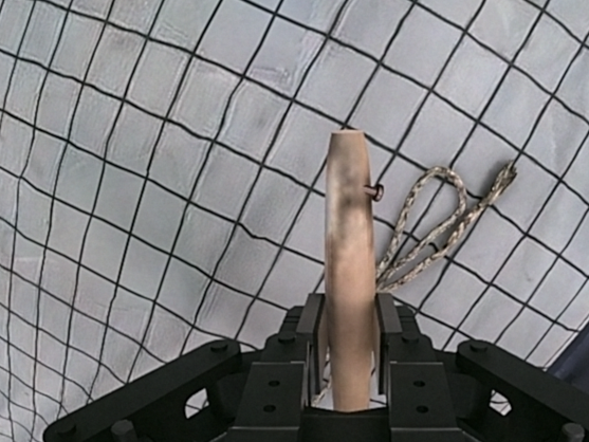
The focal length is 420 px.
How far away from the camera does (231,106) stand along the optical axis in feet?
0.916

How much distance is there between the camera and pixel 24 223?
32.8 centimetres

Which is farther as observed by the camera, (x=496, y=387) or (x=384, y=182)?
(x=384, y=182)

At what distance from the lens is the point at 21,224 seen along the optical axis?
32.8 centimetres

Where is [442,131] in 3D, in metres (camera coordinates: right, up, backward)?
(0.098, 0.062, -0.268)

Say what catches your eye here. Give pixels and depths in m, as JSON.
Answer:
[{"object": "wooden stick", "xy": [353, 171], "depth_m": 0.128}, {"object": "knotted beige rope", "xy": [504, 181], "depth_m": 0.264}]

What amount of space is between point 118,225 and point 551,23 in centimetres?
35.1

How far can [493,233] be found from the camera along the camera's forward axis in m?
0.285

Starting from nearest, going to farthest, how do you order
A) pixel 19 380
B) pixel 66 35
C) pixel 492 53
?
1. pixel 492 53
2. pixel 66 35
3. pixel 19 380

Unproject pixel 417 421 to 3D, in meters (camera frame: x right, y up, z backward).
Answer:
(0.021, -0.035, -0.066)

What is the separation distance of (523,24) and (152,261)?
32.4cm

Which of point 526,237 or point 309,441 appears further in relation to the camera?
point 526,237

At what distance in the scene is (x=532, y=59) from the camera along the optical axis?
24.2 cm

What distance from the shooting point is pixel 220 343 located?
4.32 inches

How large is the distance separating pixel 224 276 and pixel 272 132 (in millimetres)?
113

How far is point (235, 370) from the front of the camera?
10.7 centimetres

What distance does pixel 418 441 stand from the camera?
0.058m

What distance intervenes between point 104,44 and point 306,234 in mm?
206
